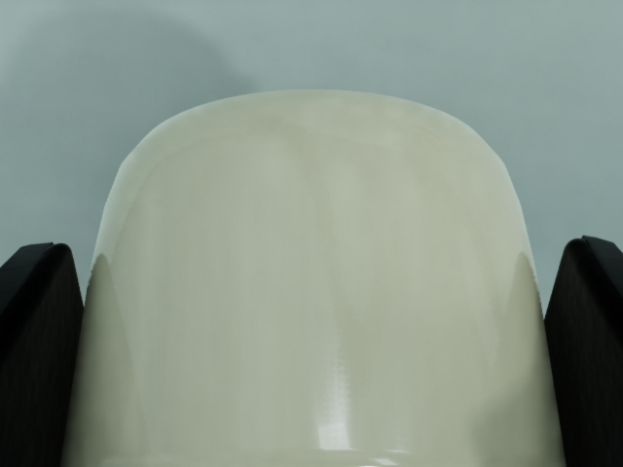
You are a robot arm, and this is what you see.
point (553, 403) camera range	8.9 cm
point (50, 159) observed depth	24.8 cm
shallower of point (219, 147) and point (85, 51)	Point (219, 147)
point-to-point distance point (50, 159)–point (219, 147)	17.6 cm
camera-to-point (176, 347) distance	7.8 cm
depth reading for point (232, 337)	7.6 cm
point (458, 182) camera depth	8.6 cm
